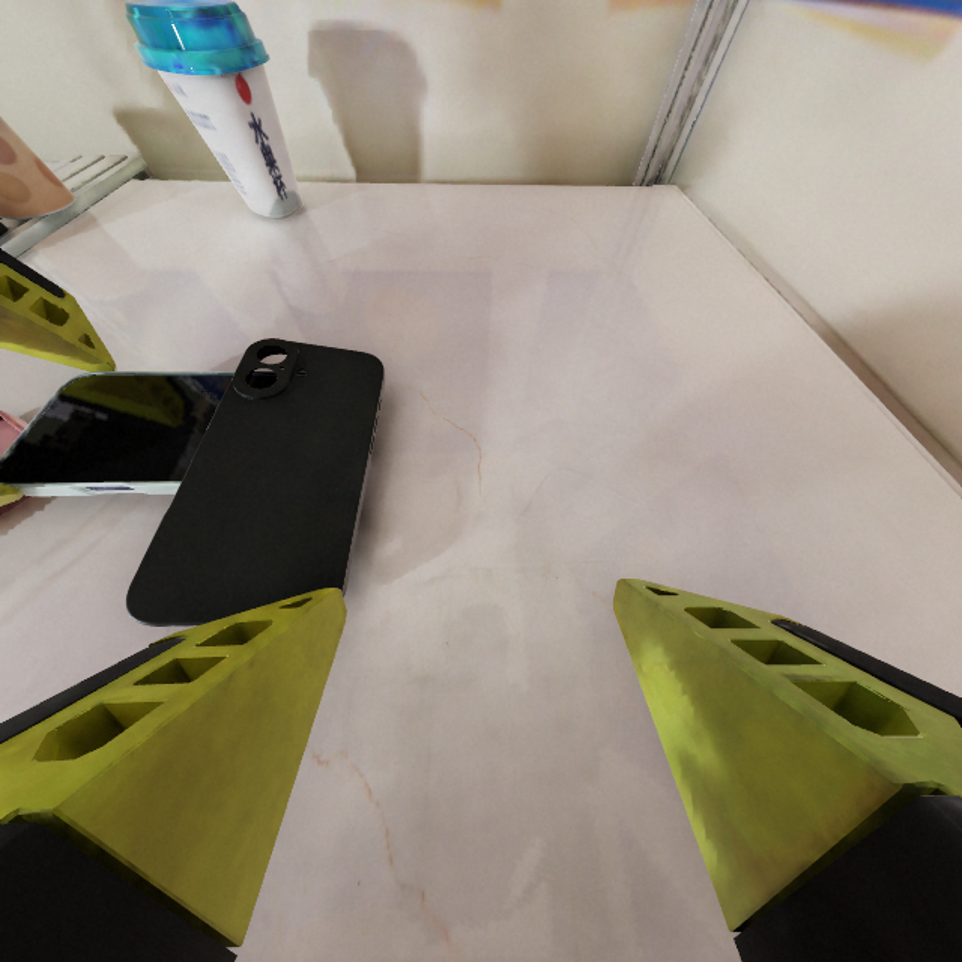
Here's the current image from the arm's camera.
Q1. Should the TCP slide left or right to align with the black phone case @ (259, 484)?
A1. left

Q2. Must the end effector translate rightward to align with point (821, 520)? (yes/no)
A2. yes

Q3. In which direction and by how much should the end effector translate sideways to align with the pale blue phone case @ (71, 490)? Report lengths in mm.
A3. 194 left

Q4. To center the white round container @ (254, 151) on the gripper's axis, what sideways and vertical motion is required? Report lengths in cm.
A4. 20.9 left; 25.6 up

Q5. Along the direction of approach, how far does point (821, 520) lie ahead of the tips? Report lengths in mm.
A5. 57

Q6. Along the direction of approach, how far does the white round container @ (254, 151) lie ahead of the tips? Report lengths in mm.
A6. 297

